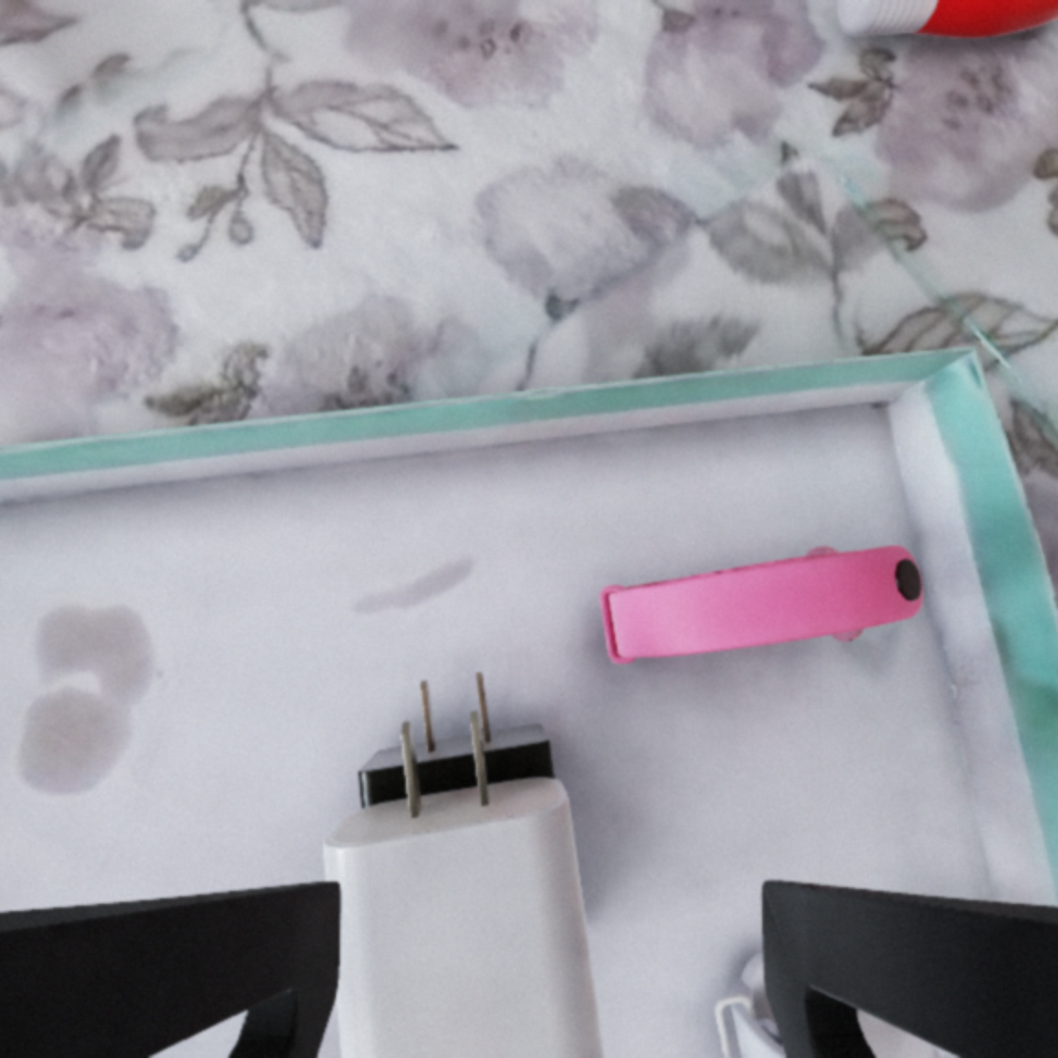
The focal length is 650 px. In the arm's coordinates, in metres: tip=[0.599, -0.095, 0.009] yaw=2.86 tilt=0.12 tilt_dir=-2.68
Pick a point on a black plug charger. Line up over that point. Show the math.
Black plug charger: pixel (531, 761)
Going straight down, the gripper lands at: (541, 880)
Error right in the picture ≈ -0.001 m
Error up in the picture ≈ 0.013 m
Picture right, in the arm's axes = (cos(yaw), sin(yaw)) = (cos(2.86), sin(2.86)) = (-0.961, 0.278)
Picture up, in the arm's axes = (-sin(yaw), cos(yaw)) = (-0.278, -0.961)
Move = error right × picture right + error up × picture up = -0.001 × (-0.961, 0.278) + 0.013 × (-0.278, -0.961) = (-0.003, -0.013) m
New position = tip + move = (0.599, -0.095) + (-0.003, -0.013) = (0.596, -0.108) m
Length of the move = √((-0.003)² + (-0.013)²) = 0.013 m
Lined up before the move (within 0.02 m)? 0.013 < 0.02, so yes
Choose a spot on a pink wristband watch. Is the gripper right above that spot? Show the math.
Pink wristband watch: pixel (717, 614)
Going straight down, the gripper lands at: (541, 880)
Error right in the picture ≈ 0.035 m
Error up in the picture ≈ 0.044 m
Picture right, in the arm's axes = (cos(yaw), sin(yaw)) = (cos(2.86), sin(2.86)) = (-0.961, 0.278)
Picture up, in the arm's axes = (-sin(yaw), cos(yaw)) = (-0.278, -0.961)
Move = error right × picture right + error up × picture up = 0.035 × (-0.961, 0.278) + 0.044 × (-0.278, -0.961) = (-0.046, -0.033) m
New position = tip + move = (0.599, -0.095) + (-0.046, -0.033) = (0.553, -0.128) m
Length of the move = √((-0.046)² + (-0.033)²) = 0.057 m
Lined up (within 0.02 m)? 0.057 ≥ 0.02, so no
